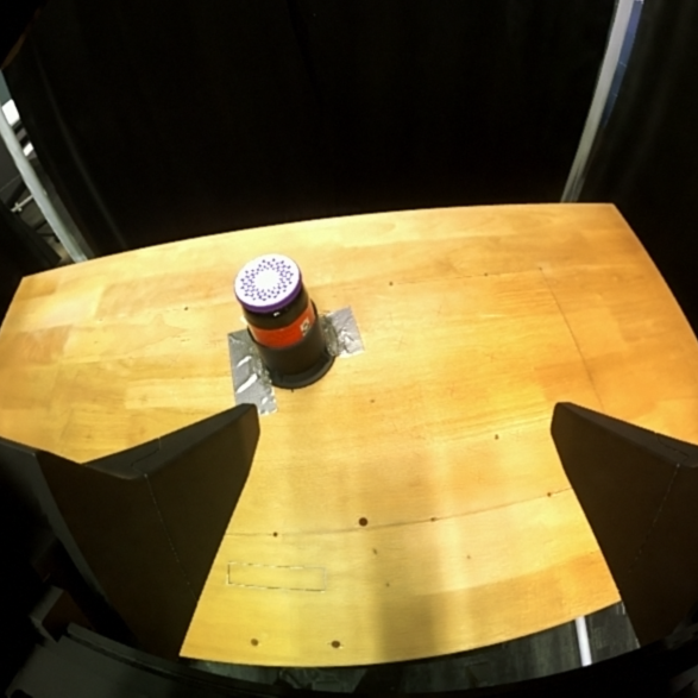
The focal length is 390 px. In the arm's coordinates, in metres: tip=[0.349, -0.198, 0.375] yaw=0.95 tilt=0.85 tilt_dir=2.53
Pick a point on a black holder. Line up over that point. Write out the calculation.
Black holder: at (306, 365)
Going straight down, the gripper lands at: (393, 519)
Error right in the image ≈ -0.097 m
Error up in the image ≈ 0.164 m
Image right, in the arm's axes = (cos(yaw), sin(yaw)) = (cos(0.95), sin(0.95)) = (0.582, 0.813)
Image up, in the arm's axes = (-sin(yaw), cos(yaw)) = (-0.813, 0.582)
Move = error right × image right + error up × image up = -0.097 × (0.582, 0.813) + 0.164 × (-0.813, 0.582) = (-0.190, 0.017) m
Goal = tip + move = (0.349, -0.198) + (-0.190, 0.017) = (0.159, -0.181) m
Length of the move = √((-0.190)² + 0.017²) = 0.191 m
Already lined up (within 0.02 m)? 0.191 ≥ 0.02, so no
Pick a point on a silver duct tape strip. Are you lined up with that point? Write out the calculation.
Silver duct tape strip: at (338, 333)
Going straight down, the gripper lands at: (393, 519)
Error right in the image ≈ -0.067 m
Error up in the image ≈ 0.220 m
Image right, in the arm's axes = (cos(yaw), sin(yaw)) = (cos(0.95), sin(0.95)) = (0.582, 0.813)
Image up, in the arm's axes = (-sin(yaw), cos(yaw)) = (-0.813, 0.582)
Move = error right × image right + error up × image up = -0.067 × (0.582, 0.813) + 0.220 × (-0.813, 0.582) = (-0.218, 0.074) m
Goal = tip + move = (0.349, -0.198) + (-0.218, 0.074) = (0.131, -0.124) m
Length of the move = √((-0.218)² + 0.074²) = 0.230 m
Lined up (within 0.02 m)? 0.230 ≥ 0.02, so no
